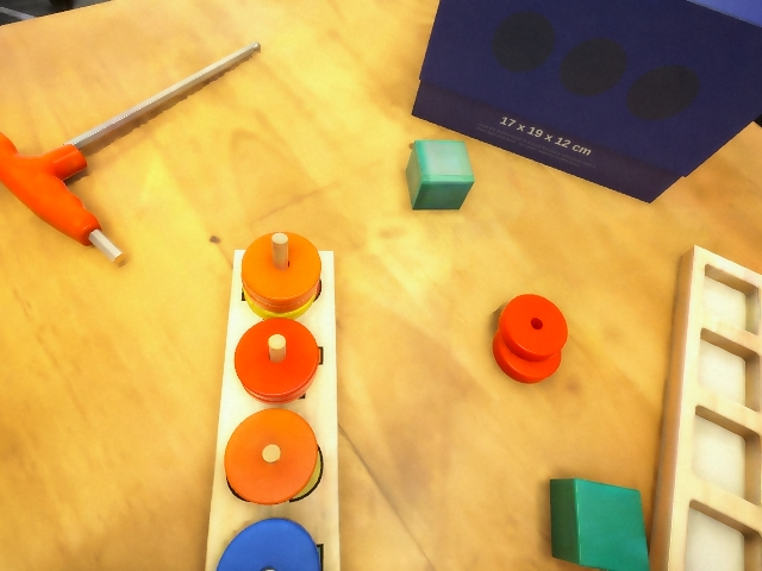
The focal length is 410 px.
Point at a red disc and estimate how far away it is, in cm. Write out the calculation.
Pixel: (547, 331)
Endpoints: (508, 304), (557, 352)
Apparent span = √((557 − 508)² + (352 − 304)²) = 69 px
Actual span ≈ 3.5 cm
Distance from the camera = focal length × actual span / apparent span = 410 × 3.5 / 69 = 20.8 cm
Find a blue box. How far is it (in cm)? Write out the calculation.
Pixel: (474, 113)
Endpoints: (415, 97), (666, 190)
Apparent span = √((666 − 415)² + (190 − 97)²) = 268 px
Actual span ≈ 18.9 cm
Distance from the camera = focal length × actual span / apparent span = 410 × 18.9 / 268 = 28.9 cm
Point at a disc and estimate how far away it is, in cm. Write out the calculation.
Pixel: (249, 449)
Endpoints: (223, 456), (317, 456)
Apparent span = 317 − 223 = 94 px
Actual span ≈ 3.7 cm
Distance from the camera = focal length × actual span / apparent span = 410 × 3.7 / 94 = 16.1 cm
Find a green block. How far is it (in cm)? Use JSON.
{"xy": [605, 515], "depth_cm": 18.3}
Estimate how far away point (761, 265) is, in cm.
29.7
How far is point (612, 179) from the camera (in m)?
0.299
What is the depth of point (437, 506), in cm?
19.7
